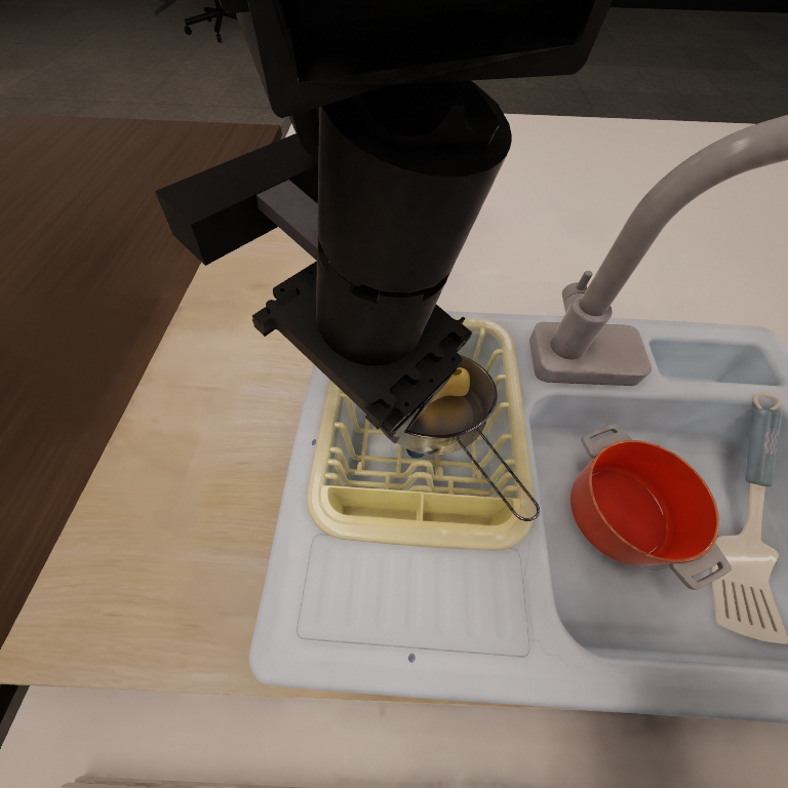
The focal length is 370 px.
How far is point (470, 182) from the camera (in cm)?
10.2
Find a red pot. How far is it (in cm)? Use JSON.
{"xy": [680, 527], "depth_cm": 28.5}
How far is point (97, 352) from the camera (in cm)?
45.9
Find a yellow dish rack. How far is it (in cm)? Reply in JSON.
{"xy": [337, 519], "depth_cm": 23.4}
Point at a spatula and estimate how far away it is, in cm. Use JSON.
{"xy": [746, 552], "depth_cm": 27.8}
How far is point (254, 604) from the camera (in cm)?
29.1
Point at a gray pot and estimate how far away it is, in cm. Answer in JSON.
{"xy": [451, 425], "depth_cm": 30.3}
